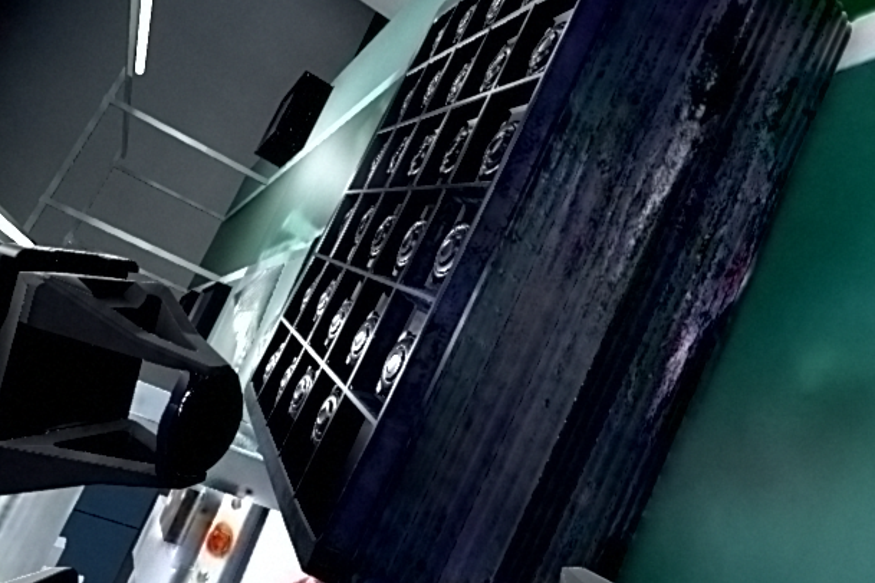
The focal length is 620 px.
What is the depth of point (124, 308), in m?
0.27
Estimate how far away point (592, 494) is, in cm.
37.5
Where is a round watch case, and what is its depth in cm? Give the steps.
Pixel: (211, 424)
Edge pixels: (196, 475), (203, 376)
Span in pixels = sqrt((203 - 196)**2 + (475 - 376)**2) = 99 px
Real span ~ 3.9 cm
Distance from the camera = focal length * real span / span in pixels = 620 * 3.9 / 99 = 24.4 cm
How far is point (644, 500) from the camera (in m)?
0.39
